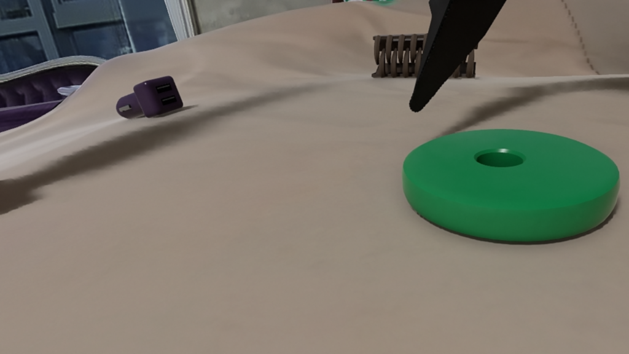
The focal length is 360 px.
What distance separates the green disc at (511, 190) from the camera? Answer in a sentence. The image puts the green disc at (511, 190) at a depth of 7.7 centimetres.
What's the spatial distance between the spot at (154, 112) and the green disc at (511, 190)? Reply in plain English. Straight-line distance, the spot at (154, 112) to the green disc at (511, 190): 25.5 centimetres.
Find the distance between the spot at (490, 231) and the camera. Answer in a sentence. In this image, the depth of the spot at (490, 231) is roughly 7.7 centimetres.
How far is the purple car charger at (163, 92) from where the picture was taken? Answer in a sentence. The depth at the purple car charger at (163, 92) is 27.2 centimetres.
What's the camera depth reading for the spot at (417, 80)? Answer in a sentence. The range from the camera to the spot at (417, 80) is 12.2 centimetres.
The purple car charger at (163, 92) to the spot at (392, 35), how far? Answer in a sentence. From the purple car charger at (163, 92) to the spot at (392, 35) it is 18.9 centimetres.
